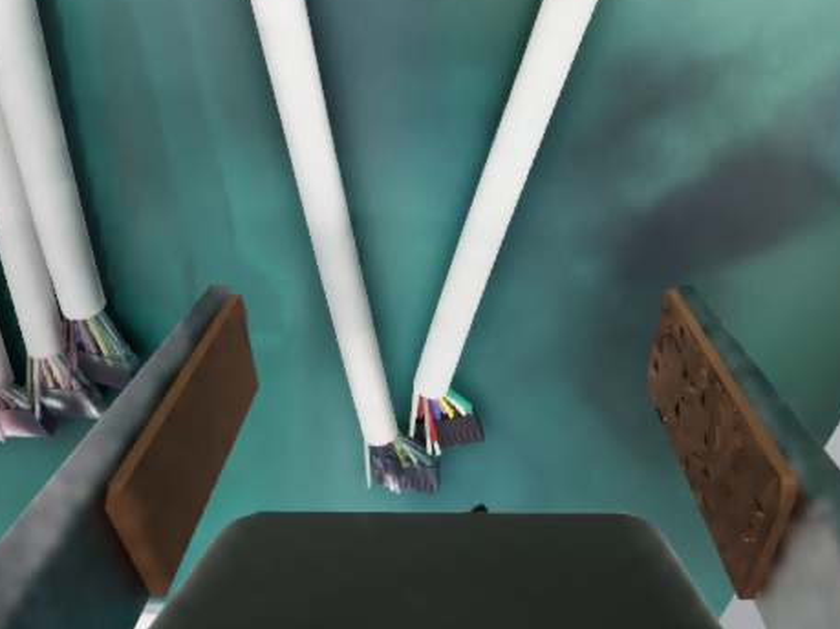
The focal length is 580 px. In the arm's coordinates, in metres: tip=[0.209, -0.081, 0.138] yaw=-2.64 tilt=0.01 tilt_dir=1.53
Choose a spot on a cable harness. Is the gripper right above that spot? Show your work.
Cable harness: pixel (32, 94)
Going straight down, the gripper lands at: (454, 211)
Gap right in the image ≈ -0.109 m
Gap up in the image ≈ 0.040 m
Image right, in the arm's axes = (cos(yaw), sin(yaw)) = (cos(-2.64), sin(-2.64)) = (-0.877, -0.481)
Image up, in the arm's axes = (-sin(yaw), cos(yaw)) = (0.481, -0.877)
Move = gap right × image right + gap up × image up = -0.109 × (-0.877, -0.481) + 0.040 × (0.481, -0.877) = (0.115, 0.017) m
New position = tip + move = (0.209, -0.081) + (0.115, 0.017) = (0.324, -0.064) m
Length of the move = √(0.115² + 0.017²) = 0.116 m
Lined up (within 0.02 m)? 0.116 ≥ 0.02, so no
